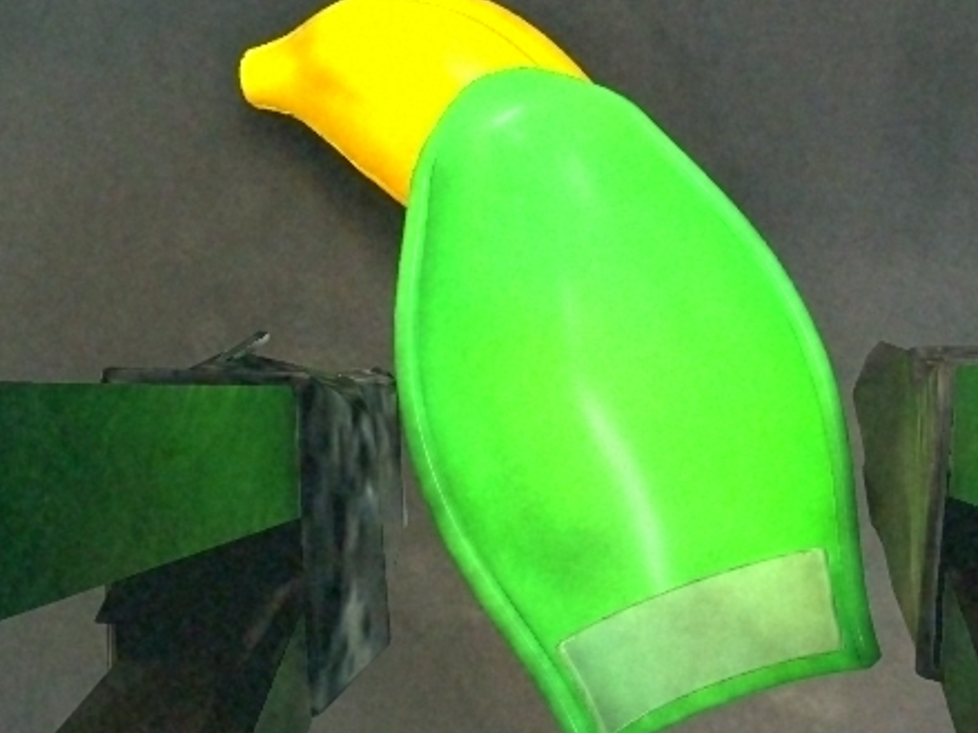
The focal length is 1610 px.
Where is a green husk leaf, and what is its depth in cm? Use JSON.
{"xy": [656, 330], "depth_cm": 13.7}
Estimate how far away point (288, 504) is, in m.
0.106
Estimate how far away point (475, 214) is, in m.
0.134
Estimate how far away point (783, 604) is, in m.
0.129
